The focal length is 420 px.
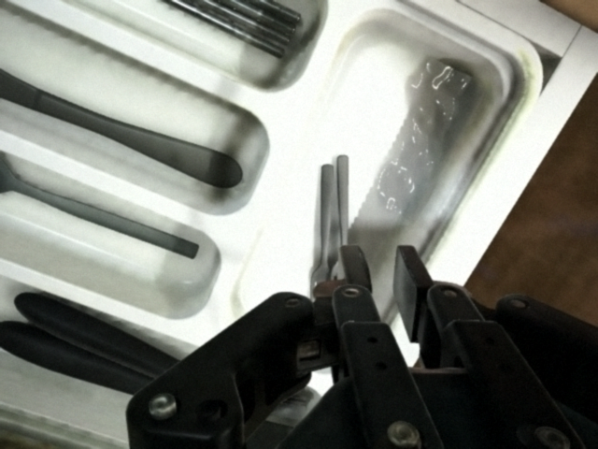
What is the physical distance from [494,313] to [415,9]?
0.136 meters

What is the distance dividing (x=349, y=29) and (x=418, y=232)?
0.364ft

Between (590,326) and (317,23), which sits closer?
(590,326)

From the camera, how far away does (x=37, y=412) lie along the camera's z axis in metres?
0.250

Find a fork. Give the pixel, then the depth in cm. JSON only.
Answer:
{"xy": [343, 186], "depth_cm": 24.1}

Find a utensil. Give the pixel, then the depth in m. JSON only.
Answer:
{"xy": [234, 5], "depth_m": 0.210}

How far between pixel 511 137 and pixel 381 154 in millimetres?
67

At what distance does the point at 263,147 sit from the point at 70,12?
107 mm

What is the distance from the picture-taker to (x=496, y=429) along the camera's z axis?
7.9 cm

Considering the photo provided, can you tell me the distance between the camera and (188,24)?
217 millimetres

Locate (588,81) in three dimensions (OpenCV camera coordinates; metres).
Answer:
(0.133, -0.065, 0.193)

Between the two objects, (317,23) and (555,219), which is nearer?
(317,23)

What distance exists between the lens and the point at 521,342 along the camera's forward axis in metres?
0.119

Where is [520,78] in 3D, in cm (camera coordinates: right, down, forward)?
(10.2, -6.7, 19.3)

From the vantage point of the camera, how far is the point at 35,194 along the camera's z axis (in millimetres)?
236

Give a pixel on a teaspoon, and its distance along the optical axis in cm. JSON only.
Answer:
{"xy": [173, 245], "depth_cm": 25.1}

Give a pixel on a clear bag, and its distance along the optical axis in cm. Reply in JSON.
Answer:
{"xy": [441, 86], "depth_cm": 22.7}

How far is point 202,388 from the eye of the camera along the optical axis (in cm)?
8.8

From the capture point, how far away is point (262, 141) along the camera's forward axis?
0.235 m

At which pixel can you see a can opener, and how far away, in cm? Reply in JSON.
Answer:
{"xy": [114, 351], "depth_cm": 24.9}

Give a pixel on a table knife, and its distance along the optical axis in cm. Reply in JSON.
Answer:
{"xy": [194, 157], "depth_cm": 23.3}

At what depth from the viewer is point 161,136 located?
23.0cm

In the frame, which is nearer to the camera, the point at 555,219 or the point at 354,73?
the point at 354,73
